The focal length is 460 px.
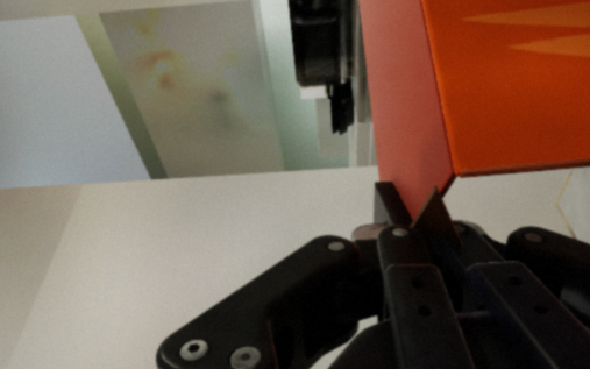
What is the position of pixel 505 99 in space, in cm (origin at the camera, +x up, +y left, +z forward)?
(1.9, -4.7, 10.3)

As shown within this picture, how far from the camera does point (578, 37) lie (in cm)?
10.7

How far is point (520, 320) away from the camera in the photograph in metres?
0.085

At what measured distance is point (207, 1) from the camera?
1883 mm

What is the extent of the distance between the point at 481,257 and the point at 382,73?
93mm

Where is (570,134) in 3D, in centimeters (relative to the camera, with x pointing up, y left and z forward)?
(1.1, -5.9, 9.8)

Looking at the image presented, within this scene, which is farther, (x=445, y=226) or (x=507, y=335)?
(x=445, y=226)

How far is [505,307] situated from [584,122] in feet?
0.143

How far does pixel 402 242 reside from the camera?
120 mm

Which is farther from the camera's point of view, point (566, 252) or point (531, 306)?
point (566, 252)

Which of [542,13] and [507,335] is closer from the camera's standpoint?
[507,335]

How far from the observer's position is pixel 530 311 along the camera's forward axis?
8.6 cm

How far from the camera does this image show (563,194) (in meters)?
0.647

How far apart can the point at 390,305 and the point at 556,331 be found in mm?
30

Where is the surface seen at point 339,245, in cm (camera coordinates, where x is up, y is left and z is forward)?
(-1.6, -1.2, 12.0)

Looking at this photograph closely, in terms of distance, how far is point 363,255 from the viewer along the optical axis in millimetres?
127

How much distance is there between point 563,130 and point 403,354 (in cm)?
5.9

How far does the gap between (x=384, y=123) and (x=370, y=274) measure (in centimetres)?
7.8

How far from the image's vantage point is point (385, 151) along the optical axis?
17.9 cm

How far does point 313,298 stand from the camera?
130 mm
